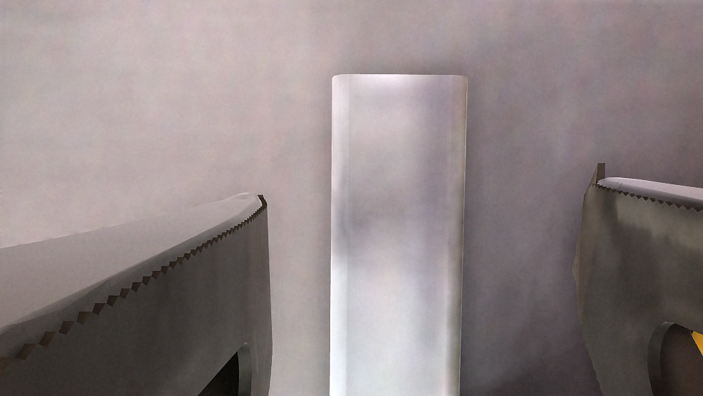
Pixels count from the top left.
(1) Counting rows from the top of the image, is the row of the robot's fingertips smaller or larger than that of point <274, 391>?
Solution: Smaller
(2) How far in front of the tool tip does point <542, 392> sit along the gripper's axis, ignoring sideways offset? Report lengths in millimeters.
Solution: 21 millimeters
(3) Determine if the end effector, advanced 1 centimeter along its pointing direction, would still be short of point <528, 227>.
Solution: Yes
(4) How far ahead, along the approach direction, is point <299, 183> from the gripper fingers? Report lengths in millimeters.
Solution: 38 millimeters
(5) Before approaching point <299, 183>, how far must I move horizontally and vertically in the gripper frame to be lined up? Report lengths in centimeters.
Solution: 1.7 centimeters to the left, 1.1 centimeters down
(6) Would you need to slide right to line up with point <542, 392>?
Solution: Yes
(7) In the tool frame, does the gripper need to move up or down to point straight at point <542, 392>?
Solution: Down
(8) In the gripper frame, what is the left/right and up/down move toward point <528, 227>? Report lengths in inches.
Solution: 0.9 inches to the right, 0.7 inches down
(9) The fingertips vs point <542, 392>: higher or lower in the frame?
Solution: Higher
